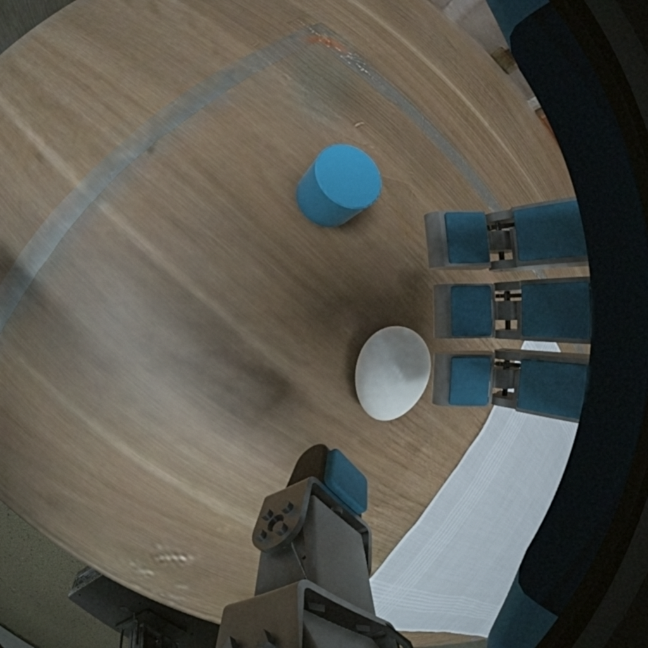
The distance of the blue cylinder at 355,175 from the white ball at 385,368 is about 11.3 centimetres.
Going straight from the spot at pixel 421,90 to the spot at pixel 79,171 covers 30.3 centimetres.
The blue cylinder at 355,175 is more remote from the camera than the spot at pixel 563,299 by 7.1 centimetres.
The image puts the spot at pixel 421,90 at a depth of 24.5 centimetres.
Measured in 3D, the distance from the spot at pixel 563,299 to the spot at pixel 549,155 is 41.2 centimetres.
The depth of the spot at pixel 549,155 exceeds that of the spot at pixel 180,277 by 16.5 centimetres.
